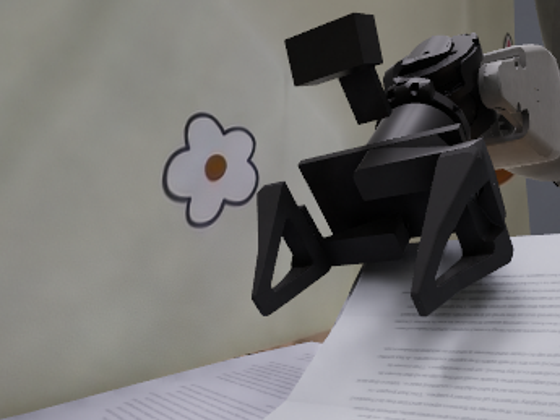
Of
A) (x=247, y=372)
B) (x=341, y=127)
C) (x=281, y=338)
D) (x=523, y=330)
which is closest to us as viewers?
(x=523, y=330)

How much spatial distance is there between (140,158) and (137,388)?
0.163m

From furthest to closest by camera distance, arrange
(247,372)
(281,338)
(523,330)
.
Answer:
(281,338), (247,372), (523,330)

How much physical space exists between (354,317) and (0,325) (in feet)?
0.742

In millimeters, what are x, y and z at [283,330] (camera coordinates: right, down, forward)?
(3, 110, 520)

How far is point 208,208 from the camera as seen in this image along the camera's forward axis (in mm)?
472

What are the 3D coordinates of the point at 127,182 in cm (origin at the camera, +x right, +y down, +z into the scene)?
(-10.9, -1.9, 42.3)

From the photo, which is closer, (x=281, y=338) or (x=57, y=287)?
(x=57, y=287)

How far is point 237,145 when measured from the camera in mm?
487

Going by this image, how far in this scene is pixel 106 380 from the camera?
41.3 cm

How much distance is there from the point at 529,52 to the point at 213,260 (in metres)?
0.289

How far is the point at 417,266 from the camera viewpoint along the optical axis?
25.7 cm

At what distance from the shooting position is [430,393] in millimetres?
247

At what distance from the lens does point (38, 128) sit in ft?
1.266

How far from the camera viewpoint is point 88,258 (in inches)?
16.03

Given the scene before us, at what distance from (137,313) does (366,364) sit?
0.213m

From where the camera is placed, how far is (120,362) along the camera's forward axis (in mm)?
421

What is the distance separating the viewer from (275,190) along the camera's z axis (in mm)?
343

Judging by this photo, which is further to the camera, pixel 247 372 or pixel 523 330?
pixel 247 372

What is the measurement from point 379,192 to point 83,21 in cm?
23.2

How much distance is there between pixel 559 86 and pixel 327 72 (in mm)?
293

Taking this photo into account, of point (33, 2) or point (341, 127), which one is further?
point (341, 127)

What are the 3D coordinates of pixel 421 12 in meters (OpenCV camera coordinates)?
(0.160, -0.221, 0.685)
